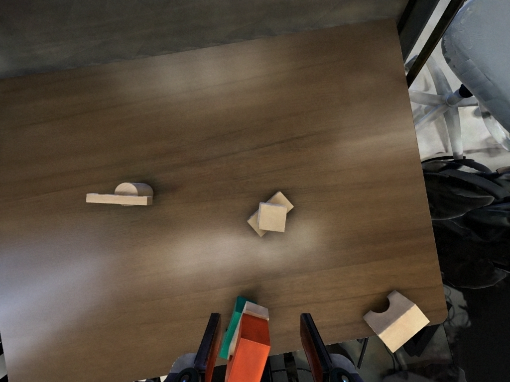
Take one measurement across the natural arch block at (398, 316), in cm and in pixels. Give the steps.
Actual size ≈ 6.1 cm
Edges: (377, 335), (414, 303)
Size in the image = √((414 − 377)² + (335 − 303)²) = 49 px
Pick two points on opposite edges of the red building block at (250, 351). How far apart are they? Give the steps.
Actual size ≈ 3.2 cm
Edges: (235, 347), (267, 357)
Size in the image = √((267 − 235)² + (357 − 347)²) = 34 px
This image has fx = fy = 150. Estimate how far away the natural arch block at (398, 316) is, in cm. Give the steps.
Distance = focal length × actual size ÷ size in the image = 150 × 6.1 ÷ 49 = 18.7 cm
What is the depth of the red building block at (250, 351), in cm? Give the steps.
Distance = focal length × actual size ÷ size in the image = 150 × 3.2 ÷ 34 = 14.1 cm
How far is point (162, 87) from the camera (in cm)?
21.9
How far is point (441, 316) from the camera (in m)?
0.22
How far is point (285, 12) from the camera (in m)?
0.20
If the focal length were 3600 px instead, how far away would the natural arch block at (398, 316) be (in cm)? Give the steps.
Distance = focal length × actual size ÷ size in the image = 3600 × 6.1 ÷ 49 = 448.2 cm
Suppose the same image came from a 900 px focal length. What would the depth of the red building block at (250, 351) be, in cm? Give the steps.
Distance = focal length × actual size ÷ size in the image = 900 × 3.2 ÷ 34 = 84.7 cm
